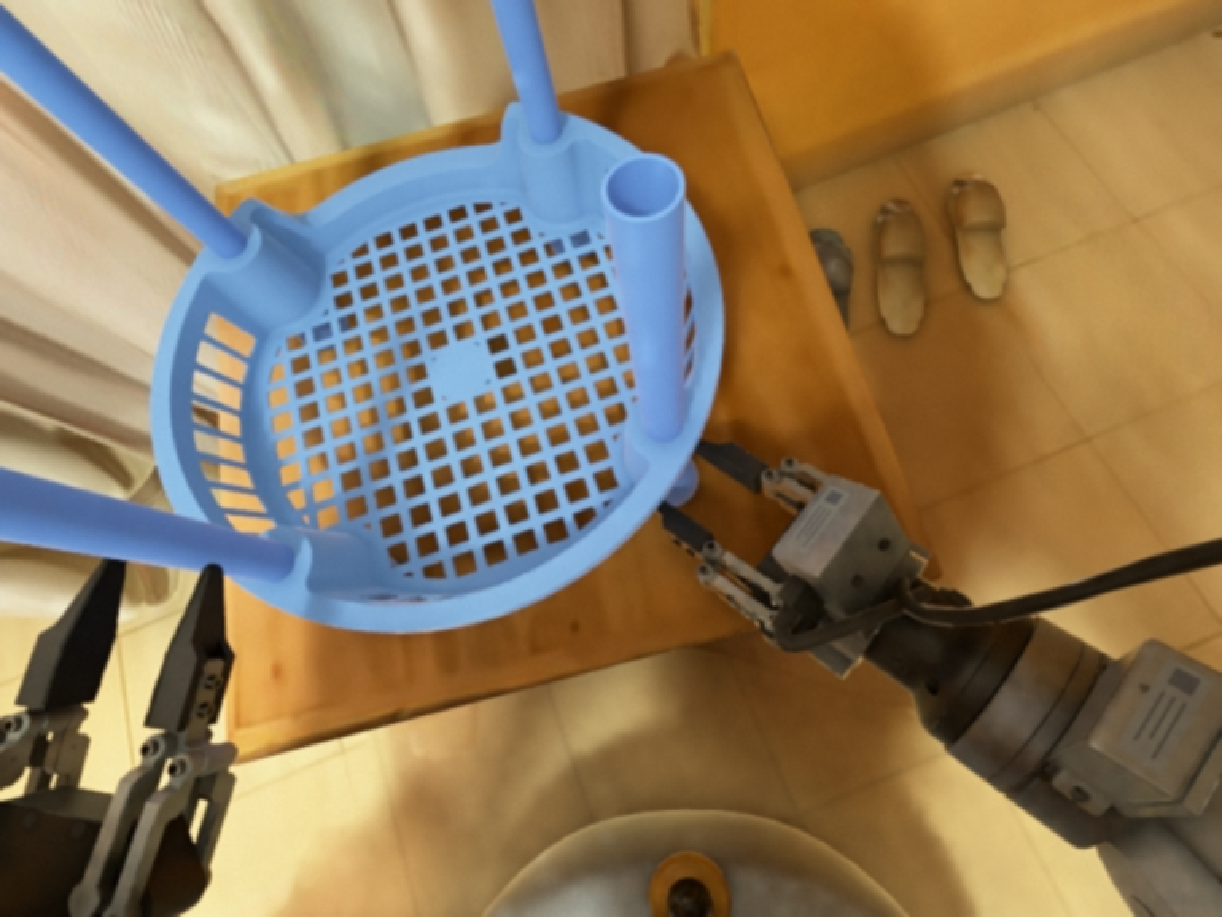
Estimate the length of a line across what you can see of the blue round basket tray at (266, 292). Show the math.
True size ≈ 32.8 cm
Edges: (162, 484), (719, 281)
Size in the image = √((719 − 162)² + (484 − 281)²) = 593 px
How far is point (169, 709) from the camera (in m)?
0.214
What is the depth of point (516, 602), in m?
0.283
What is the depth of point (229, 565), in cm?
26.2
